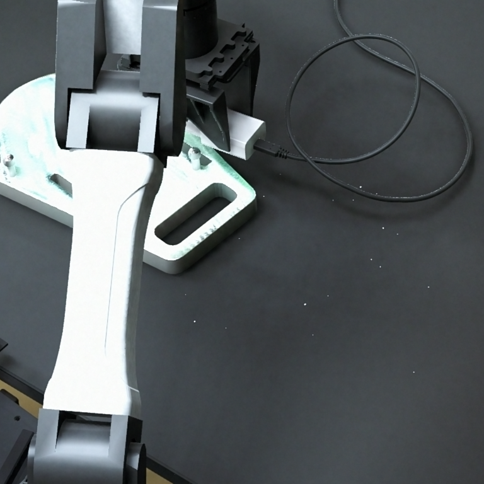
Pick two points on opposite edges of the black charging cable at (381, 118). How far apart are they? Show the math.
True size ≈ 13.9 cm
Edges: (342, 187), (415, 58)
Apparent size = sqrt((415 - 342)^2 + (187 - 58)^2) = 148 px
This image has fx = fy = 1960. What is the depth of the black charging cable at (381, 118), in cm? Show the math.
Distance = focal length * true size / apparent size = 1960 * 13.9 / 148 = 184.1 cm
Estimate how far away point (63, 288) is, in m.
1.78
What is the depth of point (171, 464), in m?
1.64
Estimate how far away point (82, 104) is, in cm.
144.9
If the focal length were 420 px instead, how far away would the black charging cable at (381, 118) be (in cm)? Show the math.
Distance = focal length * true size / apparent size = 420 * 13.9 / 148 = 39.4 cm
